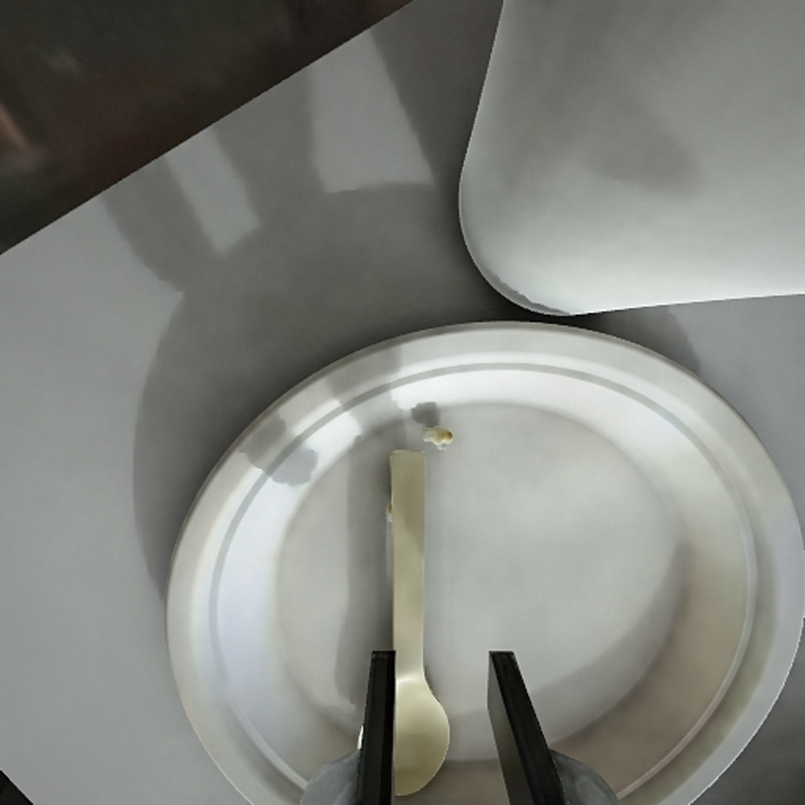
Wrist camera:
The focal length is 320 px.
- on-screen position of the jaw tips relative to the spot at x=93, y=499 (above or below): below
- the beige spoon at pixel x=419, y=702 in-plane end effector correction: left 5 mm; down 42 mm
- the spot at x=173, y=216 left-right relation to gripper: left
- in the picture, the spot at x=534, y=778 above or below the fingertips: below
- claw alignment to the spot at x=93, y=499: left 129 mm; up 46 mm
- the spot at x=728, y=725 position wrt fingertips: right 110 mm; down 38 mm; forward 13 mm
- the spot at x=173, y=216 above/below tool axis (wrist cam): up 146 mm
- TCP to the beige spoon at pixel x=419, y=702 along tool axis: 24 mm
